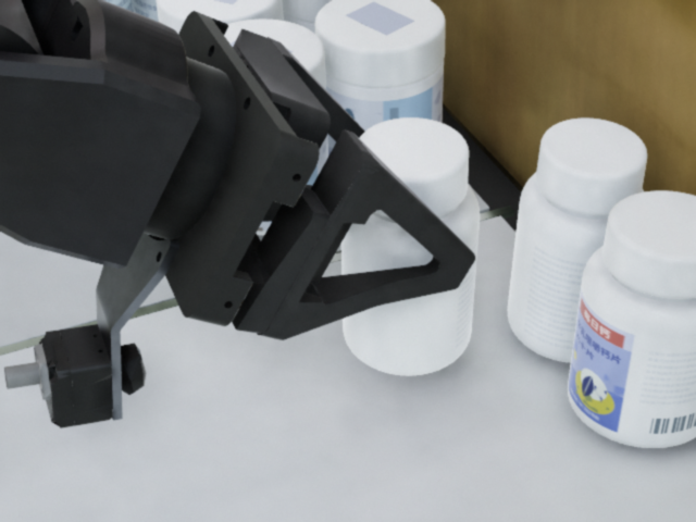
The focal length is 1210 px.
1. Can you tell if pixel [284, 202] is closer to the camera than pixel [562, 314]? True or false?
True
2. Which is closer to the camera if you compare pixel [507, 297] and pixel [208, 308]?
Pixel [208, 308]
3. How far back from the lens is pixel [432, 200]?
40.4 centimetres
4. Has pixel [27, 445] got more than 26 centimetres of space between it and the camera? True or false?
True
